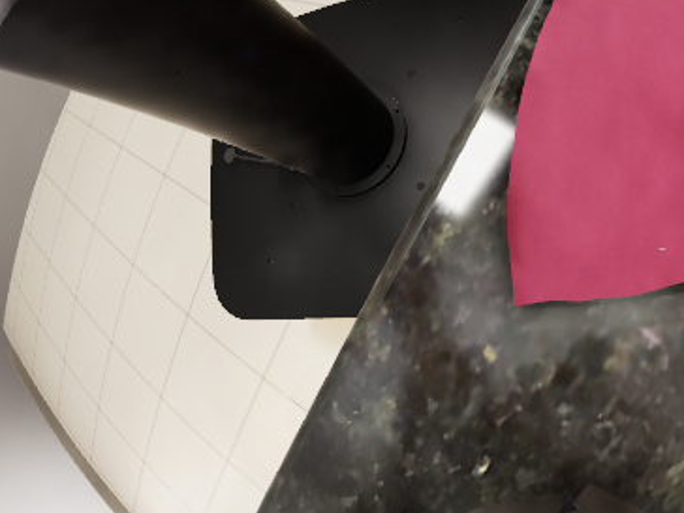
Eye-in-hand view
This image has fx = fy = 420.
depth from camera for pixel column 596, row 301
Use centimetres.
12.4
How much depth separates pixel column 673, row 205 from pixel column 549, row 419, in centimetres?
2.2
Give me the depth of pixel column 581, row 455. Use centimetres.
12.2
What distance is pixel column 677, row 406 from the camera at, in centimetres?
10.7
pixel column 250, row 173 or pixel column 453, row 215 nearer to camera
pixel column 453, row 215
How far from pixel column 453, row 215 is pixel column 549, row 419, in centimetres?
8.2
